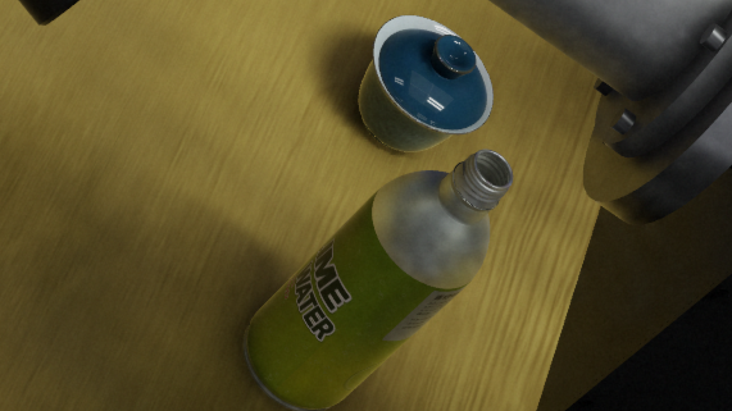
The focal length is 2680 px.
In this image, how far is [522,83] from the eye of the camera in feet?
5.476

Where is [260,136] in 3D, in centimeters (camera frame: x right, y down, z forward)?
(-6.0, -3.9, 152.0)

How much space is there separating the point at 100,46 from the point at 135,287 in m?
0.157

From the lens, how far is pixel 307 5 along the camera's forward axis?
1.601 meters

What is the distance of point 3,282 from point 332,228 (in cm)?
22.4

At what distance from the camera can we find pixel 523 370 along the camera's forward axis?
1.532 meters

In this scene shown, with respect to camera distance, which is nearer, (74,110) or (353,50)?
(74,110)

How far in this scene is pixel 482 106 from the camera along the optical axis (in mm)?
1556

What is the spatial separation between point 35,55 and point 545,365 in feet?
1.127

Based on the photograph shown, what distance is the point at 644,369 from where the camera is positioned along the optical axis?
0.951 metres

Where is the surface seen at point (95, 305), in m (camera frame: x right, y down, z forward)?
(-0.140, 0.052, 1.388)

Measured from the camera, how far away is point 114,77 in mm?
1484

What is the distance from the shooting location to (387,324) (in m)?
1.356

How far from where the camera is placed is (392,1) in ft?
5.398

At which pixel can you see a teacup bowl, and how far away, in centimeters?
(382, 127), 154.8 centimeters

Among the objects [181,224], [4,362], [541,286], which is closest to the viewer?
[4,362]

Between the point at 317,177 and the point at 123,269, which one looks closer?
the point at 123,269

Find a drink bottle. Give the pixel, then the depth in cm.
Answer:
[351, 329], 136.3 cm

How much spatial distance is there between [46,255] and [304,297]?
0.136 m
